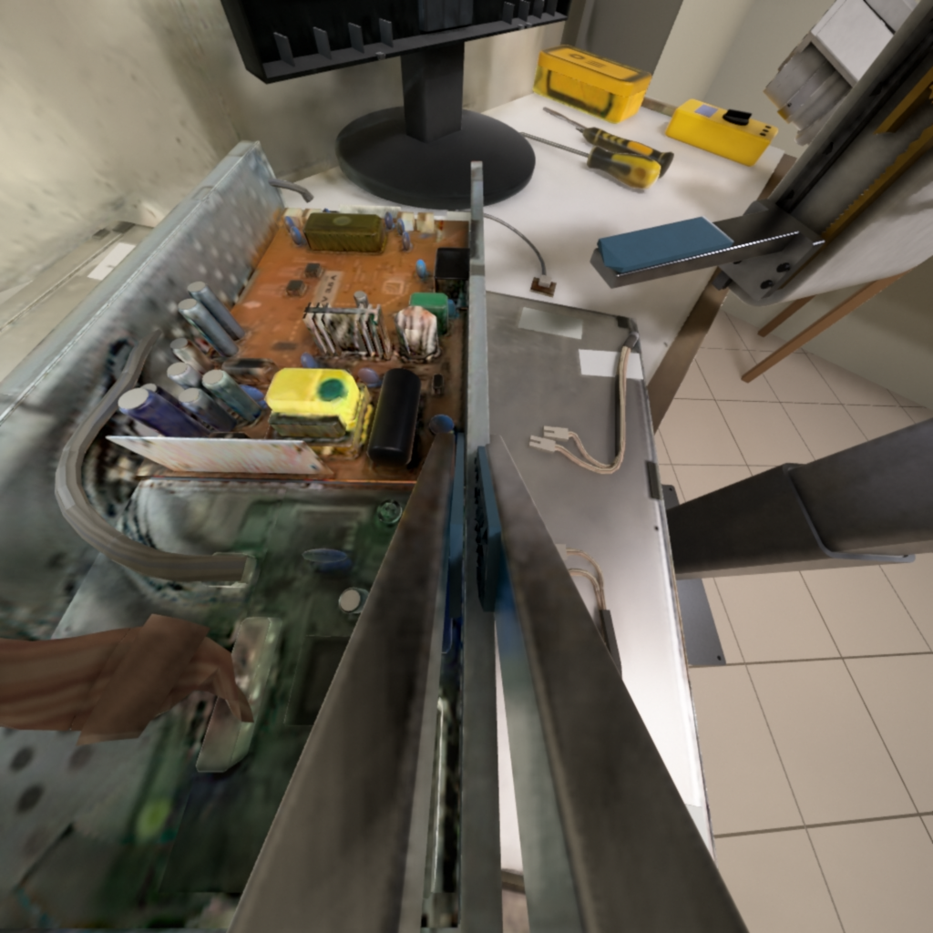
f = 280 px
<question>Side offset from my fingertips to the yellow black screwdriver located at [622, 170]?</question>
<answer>16.9 cm to the right</answer>
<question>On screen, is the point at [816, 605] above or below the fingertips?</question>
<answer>below</answer>
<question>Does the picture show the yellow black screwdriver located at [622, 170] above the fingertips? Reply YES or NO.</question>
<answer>YES</answer>
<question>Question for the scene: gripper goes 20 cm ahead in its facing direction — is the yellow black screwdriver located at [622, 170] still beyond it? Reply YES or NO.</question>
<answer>YES</answer>
